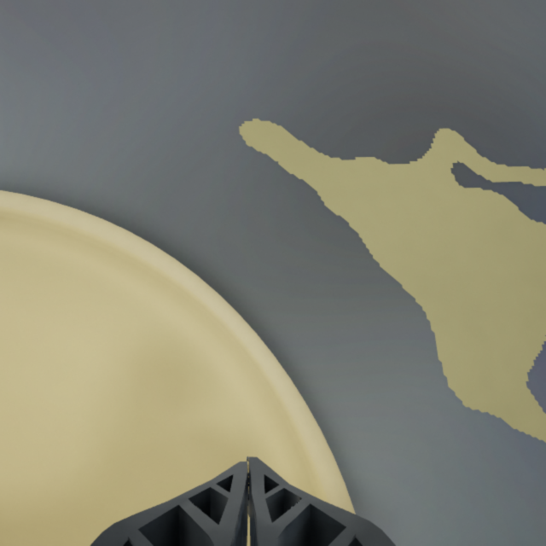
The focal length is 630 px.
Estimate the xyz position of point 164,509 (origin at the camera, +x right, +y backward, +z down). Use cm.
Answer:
(-1.5, -8.5, 3.2)

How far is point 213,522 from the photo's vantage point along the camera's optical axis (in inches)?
3.16

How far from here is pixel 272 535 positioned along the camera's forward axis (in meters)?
0.076

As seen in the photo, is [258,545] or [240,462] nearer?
[258,545]

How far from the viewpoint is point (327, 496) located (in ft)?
0.764

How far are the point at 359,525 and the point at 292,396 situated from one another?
166 mm

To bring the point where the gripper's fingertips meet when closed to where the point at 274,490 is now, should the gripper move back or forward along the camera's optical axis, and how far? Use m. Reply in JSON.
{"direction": "back", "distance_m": 0.022}

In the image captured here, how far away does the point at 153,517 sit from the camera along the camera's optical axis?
0.269 ft

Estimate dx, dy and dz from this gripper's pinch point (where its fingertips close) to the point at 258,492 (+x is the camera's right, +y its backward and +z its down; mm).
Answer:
(2, 23, -10)

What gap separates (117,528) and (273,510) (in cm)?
2.7

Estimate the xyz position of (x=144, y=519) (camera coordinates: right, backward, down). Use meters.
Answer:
(-0.016, -0.081, 0.032)

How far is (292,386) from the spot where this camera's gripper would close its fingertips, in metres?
0.128

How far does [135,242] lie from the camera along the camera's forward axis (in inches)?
9.92

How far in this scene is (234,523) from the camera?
0.080m

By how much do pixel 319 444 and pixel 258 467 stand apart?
0.443 feet

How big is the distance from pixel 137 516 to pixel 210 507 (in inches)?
0.74

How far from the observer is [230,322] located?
0.813 feet

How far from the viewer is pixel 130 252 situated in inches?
9.89

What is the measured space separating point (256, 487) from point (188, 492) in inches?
0.42

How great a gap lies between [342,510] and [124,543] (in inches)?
1.11

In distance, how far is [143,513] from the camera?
0.083m

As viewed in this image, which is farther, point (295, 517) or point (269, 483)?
point (269, 483)

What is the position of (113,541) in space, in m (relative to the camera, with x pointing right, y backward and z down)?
(-0.019, -0.074, 0.031)

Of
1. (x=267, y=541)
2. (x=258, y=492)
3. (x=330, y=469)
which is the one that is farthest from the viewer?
(x=330, y=469)

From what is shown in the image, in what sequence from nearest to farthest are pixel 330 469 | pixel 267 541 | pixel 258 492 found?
pixel 267 541 < pixel 258 492 < pixel 330 469

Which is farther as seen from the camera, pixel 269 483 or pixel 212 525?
pixel 269 483

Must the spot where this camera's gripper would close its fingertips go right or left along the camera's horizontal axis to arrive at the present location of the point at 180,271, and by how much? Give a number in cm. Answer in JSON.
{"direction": "left", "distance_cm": 3.3}
